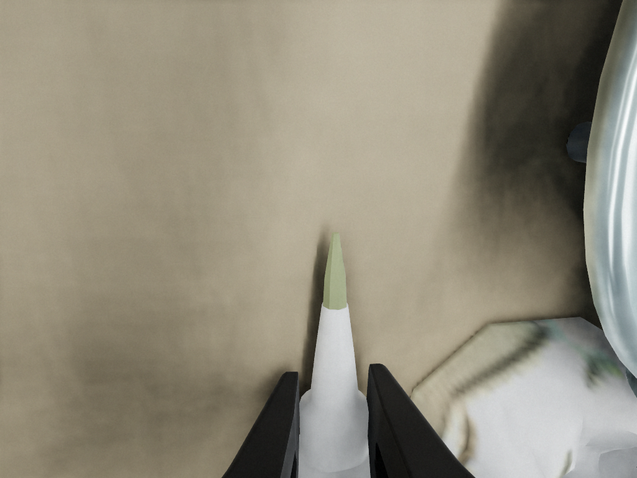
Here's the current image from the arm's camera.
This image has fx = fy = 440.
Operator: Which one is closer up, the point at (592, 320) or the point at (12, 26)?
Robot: point at (12, 26)
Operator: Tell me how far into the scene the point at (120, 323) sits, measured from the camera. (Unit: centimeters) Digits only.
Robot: 8.5
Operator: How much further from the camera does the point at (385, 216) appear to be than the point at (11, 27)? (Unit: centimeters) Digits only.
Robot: 2.9
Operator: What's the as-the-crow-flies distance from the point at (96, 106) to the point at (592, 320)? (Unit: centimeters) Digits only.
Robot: 13.5
